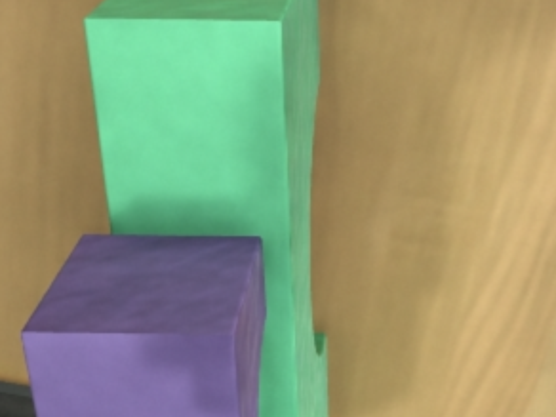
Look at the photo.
closer to viewer the green arch block at x=197, y=12 vs the point at x=387, y=389 - The green arch block at x=197, y=12
closer to viewer the point at x=134, y=362 vs the point at x=176, y=221 - The point at x=134, y=362
closer to viewer the point at x=8, y=29 vs the point at x=263, y=219 - The point at x=263, y=219
camera range to the point at x=218, y=134 - 21cm
depth to the point at x=147, y=27 - 20cm
